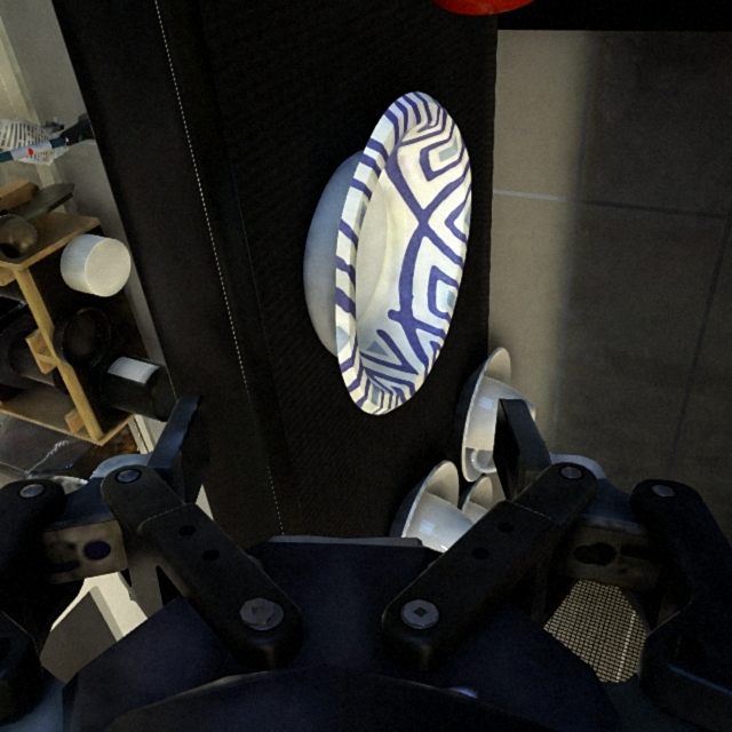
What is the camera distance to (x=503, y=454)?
0.18 meters

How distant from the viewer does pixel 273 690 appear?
0.238 ft

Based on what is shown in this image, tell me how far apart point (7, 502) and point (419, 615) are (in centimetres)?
8.9

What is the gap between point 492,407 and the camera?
1.872ft

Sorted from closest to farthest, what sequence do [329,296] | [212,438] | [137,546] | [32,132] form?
[137,546] < [329,296] < [212,438] < [32,132]

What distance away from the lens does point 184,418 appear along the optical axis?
7.02 inches

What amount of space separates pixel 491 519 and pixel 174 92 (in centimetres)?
17.6

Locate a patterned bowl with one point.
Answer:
(384, 206)

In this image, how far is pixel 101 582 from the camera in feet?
3.87

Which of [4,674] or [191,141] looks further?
[191,141]

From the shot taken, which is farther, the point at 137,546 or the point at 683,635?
the point at 137,546

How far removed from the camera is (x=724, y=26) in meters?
0.40

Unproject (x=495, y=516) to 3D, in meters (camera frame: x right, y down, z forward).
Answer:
(0.025, 0.029, 0.131)

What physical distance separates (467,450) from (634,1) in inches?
14.36

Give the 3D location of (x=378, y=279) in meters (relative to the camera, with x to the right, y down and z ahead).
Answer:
(0.007, -0.049, 0.389)

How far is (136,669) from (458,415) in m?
0.48

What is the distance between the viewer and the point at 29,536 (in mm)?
134

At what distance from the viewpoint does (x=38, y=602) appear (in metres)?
0.15
